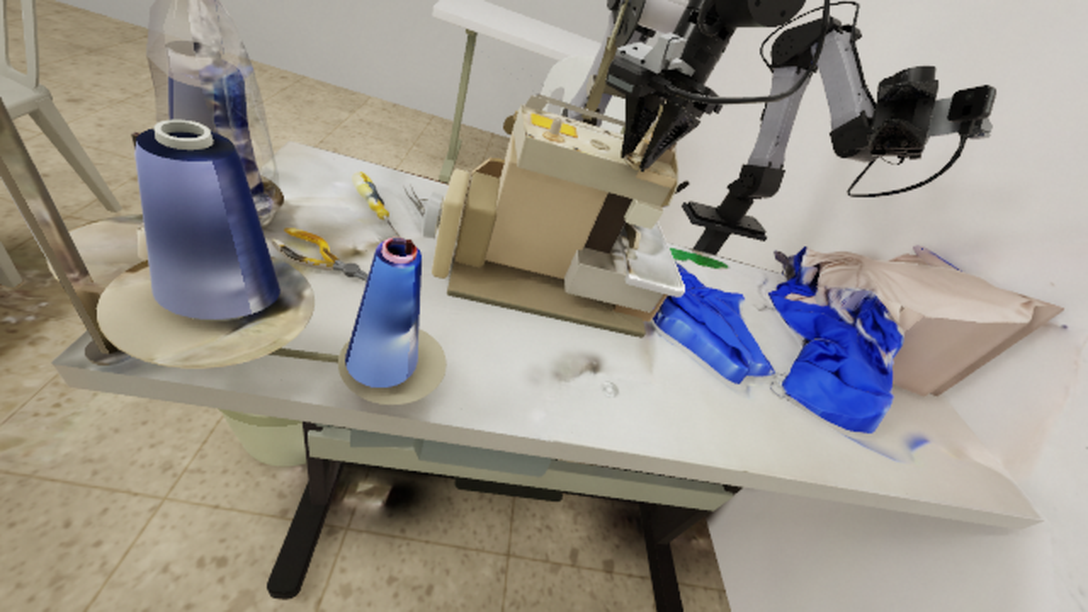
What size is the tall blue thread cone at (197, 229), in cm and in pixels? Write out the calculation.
Physical span ≈ 14.6 cm
Opposite edges: (164, 120), (225, 321)
Apparent span = sqrt((225 - 164)^2 + (321 - 120)^2) = 210 px
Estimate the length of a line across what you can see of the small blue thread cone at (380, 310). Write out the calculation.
Physical span ≈ 5.2 cm
Opposite edges: (360, 305), (419, 321)
Apparent span = sqrt((419 - 360)^2 + (321 - 305)^2) = 61 px
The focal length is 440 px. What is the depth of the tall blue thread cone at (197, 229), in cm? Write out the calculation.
Depth = focal length * physical span / apparent span = 440 * 14.6 / 210 = 30.6 cm
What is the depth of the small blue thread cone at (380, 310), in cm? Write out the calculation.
Depth = focal length * physical span / apparent span = 440 * 5.2 / 61 = 37.5 cm
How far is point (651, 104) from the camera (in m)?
0.503
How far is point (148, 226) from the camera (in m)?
0.299
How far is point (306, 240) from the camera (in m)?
0.588
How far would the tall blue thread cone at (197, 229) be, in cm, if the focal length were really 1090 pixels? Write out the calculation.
Depth = focal length * physical span / apparent span = 1090 * 14.6 / 210 = 75.8 cm
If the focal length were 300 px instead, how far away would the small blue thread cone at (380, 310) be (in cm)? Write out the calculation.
Depth = focal length * physical span / apparent span = 300 * 5.2 / 61 = 25.6 cm
